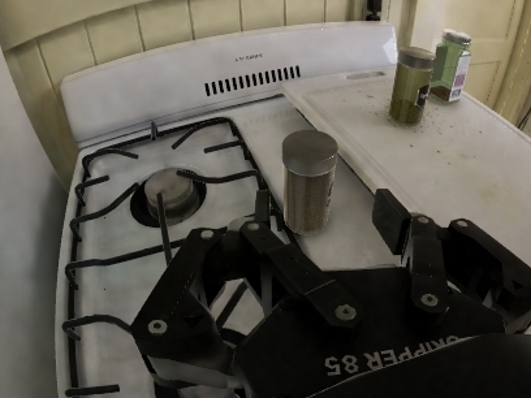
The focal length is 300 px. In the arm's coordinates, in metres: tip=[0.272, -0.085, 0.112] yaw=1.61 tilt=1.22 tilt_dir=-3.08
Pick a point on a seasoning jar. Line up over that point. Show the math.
Seasoning jar: at (303, 189)
Where the gripper would land: (310, 290)
Gap right in the picture ≈ -0.004 m
Gap up in the picture ≈ 0.050 m
Picture right, in the arm's axes = (cos(yaw), sin(yaw)) = (cos(1.61), sin(1.61)) = (-0.039, 0.999)
Picture up, in the arm's axes = (-sin(yaw), cos(yaw)) = (-0.999, -0.039)
Move = gap right × picture right + gap up × picture up = -0.004 × (-0.039, 0.999) + 0.050 × (-0.999, -0.039) = (-0.050, -0.006) m
Target = tip + move = (0.272, -0.085) + (-0.050, -0.006) = (0.222, -0.091) m
Distance to move = √((-0.050)² + (-0.006)²) = 0.050 m
Already lined up (within 0.02 m)? 0.050 ≥ 0.02, so no
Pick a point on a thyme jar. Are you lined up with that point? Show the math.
Thyme jar: at (405, 104)
Where the gripper would land: (310, 290)
Gap right in the picture ≈ 0.129 m
Gap up in the picture ≈ 0.169 m
Picture right, in the arm's axes = (cos(yaw), sin(yaw)) = (cos(1.61), sin(1.61)) = (-0.039, 0.999)
Picture up, in the arm's axes = (-sin(yaw), cos(yaw)) = (-0.999, -0.039)
Move = gap right × picture right + gap up × picture up = 0.129 × (-0.039, 0.999) + 0.169 × (-0.999, -0.039) = (-0.174, 0.122) m
Target = tip + move = (0.272, -0.085) + (-0.174, 0.122) = (0.098, 0.037) m
Distance to move = √((-0.174)² + 0.122²) = 0.213 m
Lined up (within 0.02 m)? 0.213 ≥ 0.02, so no
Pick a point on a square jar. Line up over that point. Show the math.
Square jar: at (447, 74)
Where the gripper would land: (310, 290)
Gap right in the picture ≈ 0.219 m
Gap up in the picture ≈ 0.231 m
Picture right, in the arm's axes = (cos(yaw), sin(yaw)) = (cos(1.61), sin(1.61)) = (-0.039, 0.999)
Picture up, in the arm's axes = (-sin(yaw), cos(yaw)) = (-0.999, -0.039)
Move = gap right × picture right + gap up × picture up = 0.219 × (-0.039, 0.999) + 0.231 × (-0.999, -0.039) = (-0.239, 0.210) m
Target = tip + move = (0.272, -0.085) + (-0.239, 0.210) = (0.033, 0.125) m
Distance to move = √((-0.239)² + 0.210²) = 0.318 m
Already lined up (within 0.02 m)? 0.318 ≥ 0.02, so no
